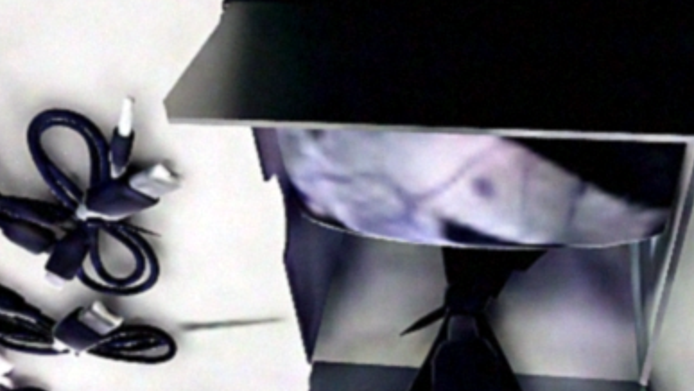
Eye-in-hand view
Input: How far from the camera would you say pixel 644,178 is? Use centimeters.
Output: 10.9
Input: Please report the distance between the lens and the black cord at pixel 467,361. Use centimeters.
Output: 12.3
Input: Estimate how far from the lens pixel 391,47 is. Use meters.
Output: 0.084
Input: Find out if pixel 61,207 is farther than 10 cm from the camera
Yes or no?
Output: yes
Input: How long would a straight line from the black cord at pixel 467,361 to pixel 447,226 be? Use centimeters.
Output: 2.1
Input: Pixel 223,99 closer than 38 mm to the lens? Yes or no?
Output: no
